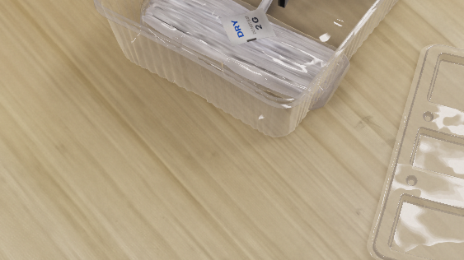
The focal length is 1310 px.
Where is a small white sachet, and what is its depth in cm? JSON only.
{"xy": [258, 23], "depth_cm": 128.3}
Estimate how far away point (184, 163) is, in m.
1.228
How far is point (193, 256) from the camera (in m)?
1.163
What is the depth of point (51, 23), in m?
1.337
